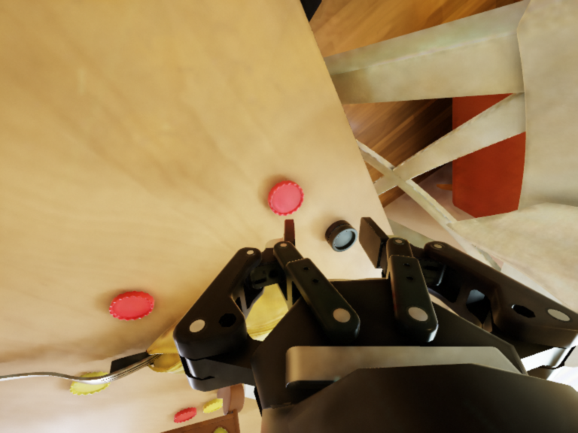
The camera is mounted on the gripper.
Let me check the distance from the fork at (116, 374) to the red disc at (287, 196). (Unit: inches)
Answer:
~8.4 in
Can you tell if the fork at (116, 374) is closer to the camera than the point at (118, 355)? Return a boolean.
Answer:
true
Which of the black disc at (346, 232) and the point at (168, 34) is at the greater distance from the camera?
Answer:
the black disc at (346, 232)
Determine the distance from the point at (202, 346) to the black disc at (346, 232). (Unit: inches)
Answer:
~7.1 in
The red disc at (287, 196) and the point at (202, 346): which one is nearer to the camera?
Answer:
the point at (202, 346)
Next, the distance between the point at (522, 269) and the point at (330, 177). (Unit: inches)
Answer:
~6.2 in
